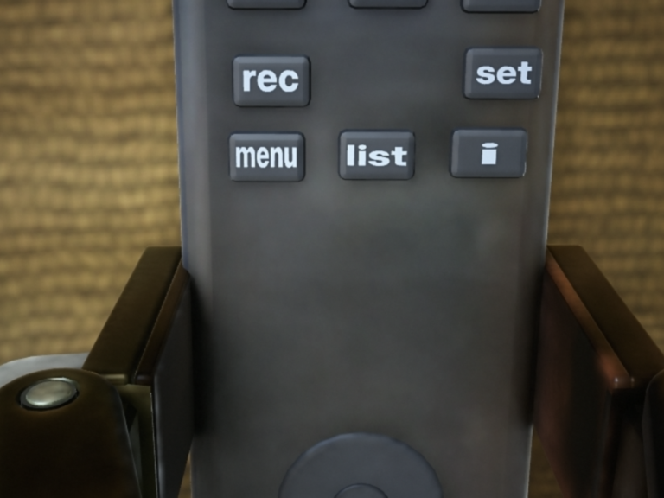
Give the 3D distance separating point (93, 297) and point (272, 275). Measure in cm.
approximately 6.3 cm
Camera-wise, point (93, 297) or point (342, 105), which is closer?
point (342, 105)
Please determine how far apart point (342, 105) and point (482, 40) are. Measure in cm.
approximately 1.7 cm
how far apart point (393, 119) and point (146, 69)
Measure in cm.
approximately 6.4 cm
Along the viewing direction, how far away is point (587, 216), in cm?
approximately 16.6 cm
